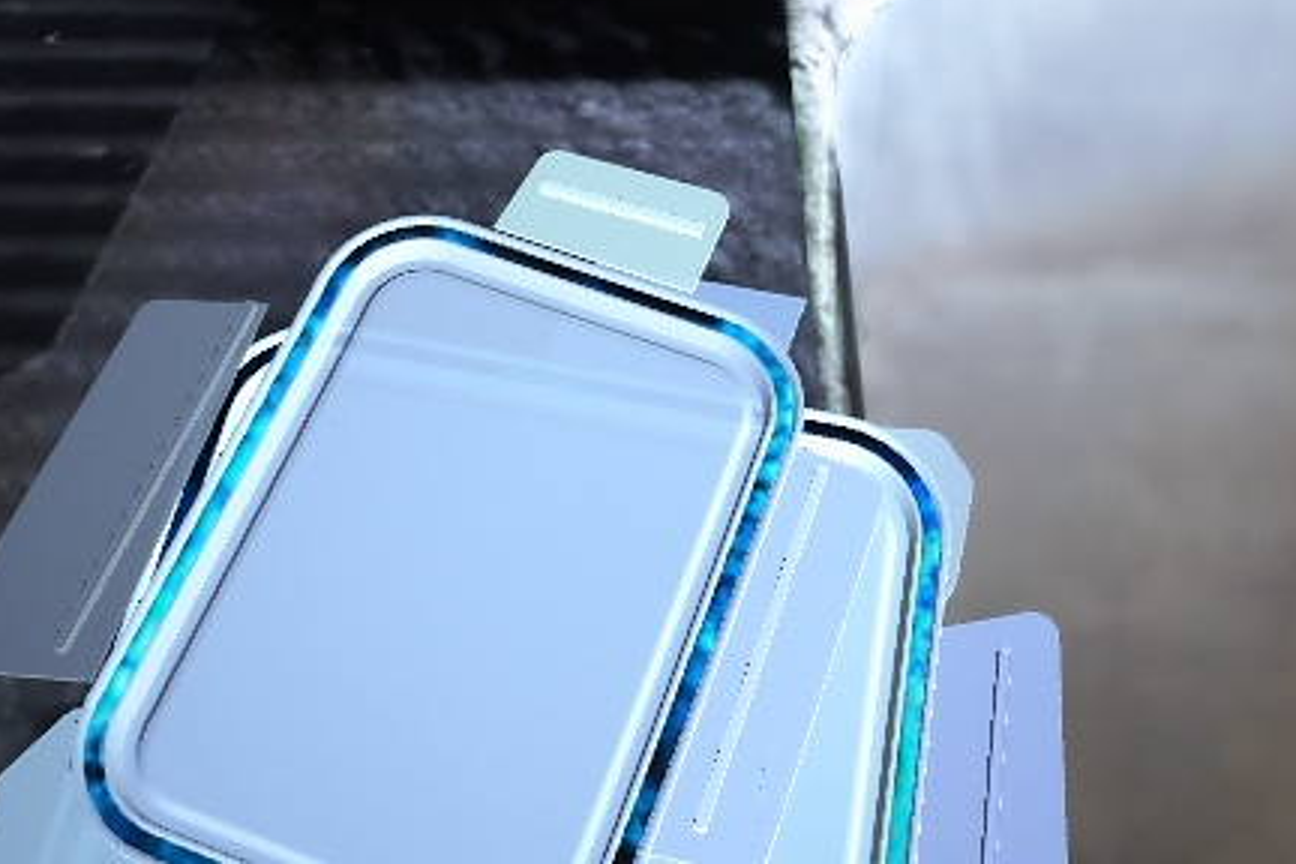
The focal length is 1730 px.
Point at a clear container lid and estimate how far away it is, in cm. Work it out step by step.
Location: (583, 628)
Edge pixels: (18, 507), (881, 507)
Size in the image = 881 - 18 = 863 px
Physical size ≈ 20.9 cm
Distance = focal length * physical size / size in the image = 1730 * 20.9 / 863 = 41.9 cm
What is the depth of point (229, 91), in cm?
50.1
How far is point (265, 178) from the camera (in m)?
0.487
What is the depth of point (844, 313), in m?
0.489
